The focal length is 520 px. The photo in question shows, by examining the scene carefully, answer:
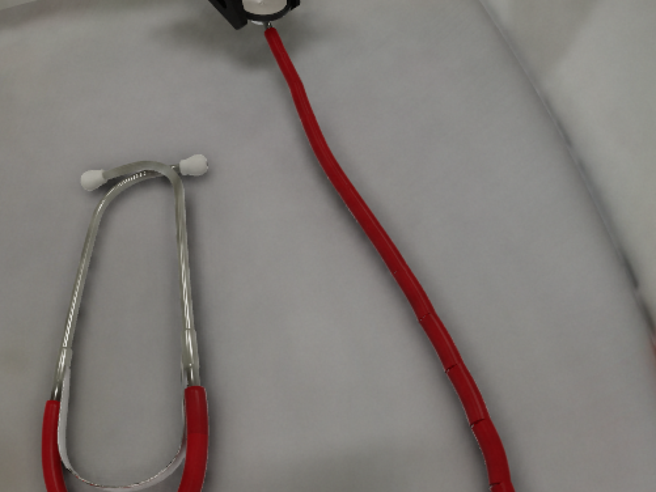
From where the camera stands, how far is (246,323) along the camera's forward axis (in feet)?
0.704

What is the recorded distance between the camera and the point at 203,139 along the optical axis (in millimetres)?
286

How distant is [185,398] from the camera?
186mm

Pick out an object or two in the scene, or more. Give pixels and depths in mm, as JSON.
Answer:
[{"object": "stethoscope hose", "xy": [475, 402], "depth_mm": 182}]

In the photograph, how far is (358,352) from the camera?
0.206 metres

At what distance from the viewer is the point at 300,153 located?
27.6 cm

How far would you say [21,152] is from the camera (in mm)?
288

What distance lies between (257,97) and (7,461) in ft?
0.791

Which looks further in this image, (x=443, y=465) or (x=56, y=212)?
(x=56, y=212)

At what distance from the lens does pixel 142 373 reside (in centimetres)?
20.0

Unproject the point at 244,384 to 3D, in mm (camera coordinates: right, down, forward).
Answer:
(-33, 54, 198)

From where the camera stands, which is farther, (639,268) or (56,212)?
(56,212)

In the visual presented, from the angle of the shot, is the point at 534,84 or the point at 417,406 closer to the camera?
the point at 417,406

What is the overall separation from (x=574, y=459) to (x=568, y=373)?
37 mm

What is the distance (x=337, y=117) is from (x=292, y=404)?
170mm

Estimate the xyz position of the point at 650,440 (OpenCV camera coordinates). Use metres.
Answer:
(0.133, 0.079, 0.175)

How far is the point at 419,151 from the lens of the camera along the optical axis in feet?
0.906

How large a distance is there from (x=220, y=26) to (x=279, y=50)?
0.114 meters
